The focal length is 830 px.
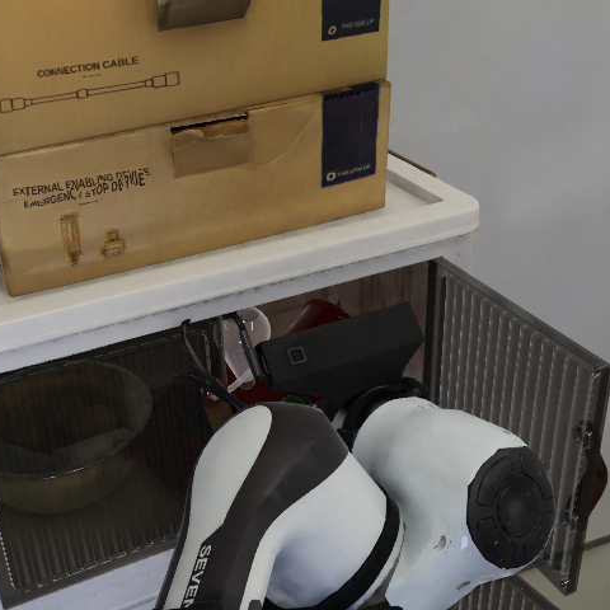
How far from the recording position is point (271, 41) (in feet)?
1.93

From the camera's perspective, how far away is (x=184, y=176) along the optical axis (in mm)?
599

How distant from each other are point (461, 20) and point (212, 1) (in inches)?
24.59

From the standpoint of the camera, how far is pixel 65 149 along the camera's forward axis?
54.8cm

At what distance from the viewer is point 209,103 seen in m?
0.59

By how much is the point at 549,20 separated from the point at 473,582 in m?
0.87

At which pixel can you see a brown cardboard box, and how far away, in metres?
[83, 228], 0.582 metres

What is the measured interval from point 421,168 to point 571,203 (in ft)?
1.95

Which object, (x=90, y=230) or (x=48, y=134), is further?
(x=90, y=230)

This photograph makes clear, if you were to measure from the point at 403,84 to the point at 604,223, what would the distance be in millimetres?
447

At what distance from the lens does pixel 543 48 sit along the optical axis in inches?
44.88

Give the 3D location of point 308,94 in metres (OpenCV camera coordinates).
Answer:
(0.002, -0.160, 0.626)

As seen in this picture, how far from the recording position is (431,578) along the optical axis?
488 mm

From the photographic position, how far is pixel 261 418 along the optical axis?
0.49 metres

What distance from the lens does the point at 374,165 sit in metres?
0.68

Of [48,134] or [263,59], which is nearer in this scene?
[48,134]

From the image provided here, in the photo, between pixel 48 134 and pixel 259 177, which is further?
pixel 259 177

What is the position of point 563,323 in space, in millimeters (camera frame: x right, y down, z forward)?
(427, 29, 1389)
